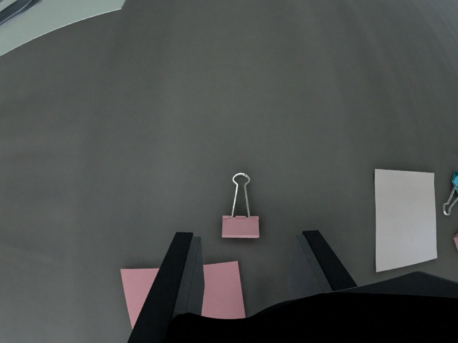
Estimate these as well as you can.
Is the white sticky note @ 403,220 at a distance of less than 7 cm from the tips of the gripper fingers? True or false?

false

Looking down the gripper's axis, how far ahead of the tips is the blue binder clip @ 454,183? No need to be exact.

5 cm

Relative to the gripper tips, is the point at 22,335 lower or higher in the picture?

lower

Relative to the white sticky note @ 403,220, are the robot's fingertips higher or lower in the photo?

lower

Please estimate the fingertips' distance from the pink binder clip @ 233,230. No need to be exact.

4 cm

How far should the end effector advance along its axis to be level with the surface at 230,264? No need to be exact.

3 cm

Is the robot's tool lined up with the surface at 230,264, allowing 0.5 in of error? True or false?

false

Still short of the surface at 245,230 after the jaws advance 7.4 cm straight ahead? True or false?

false

